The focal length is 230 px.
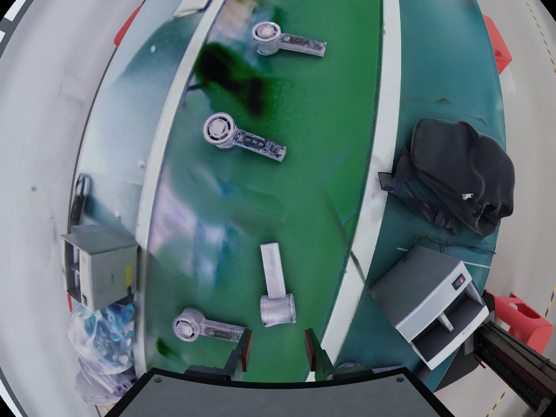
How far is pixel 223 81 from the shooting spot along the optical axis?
42.7 cm

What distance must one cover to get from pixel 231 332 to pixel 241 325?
35mm

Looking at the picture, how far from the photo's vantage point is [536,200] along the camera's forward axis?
873 millimetres

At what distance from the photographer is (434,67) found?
35.5 centimetres

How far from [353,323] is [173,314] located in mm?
383

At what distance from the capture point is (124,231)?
0.46 metres

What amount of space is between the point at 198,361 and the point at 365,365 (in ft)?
1.61

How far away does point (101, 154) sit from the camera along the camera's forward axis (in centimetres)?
46.8

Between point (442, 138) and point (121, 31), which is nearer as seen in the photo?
point (442, 138)

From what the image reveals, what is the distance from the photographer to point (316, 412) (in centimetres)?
6.9

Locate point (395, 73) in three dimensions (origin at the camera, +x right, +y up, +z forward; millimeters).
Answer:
(236, 272, 368)

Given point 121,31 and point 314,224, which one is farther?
point 121,31

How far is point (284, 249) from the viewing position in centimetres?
41.1

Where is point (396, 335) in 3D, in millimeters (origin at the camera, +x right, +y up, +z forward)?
(238, -254, 372)

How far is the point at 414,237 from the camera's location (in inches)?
14.54

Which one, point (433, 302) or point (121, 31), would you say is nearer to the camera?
point (433, 302)

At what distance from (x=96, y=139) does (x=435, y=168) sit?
0.78 m
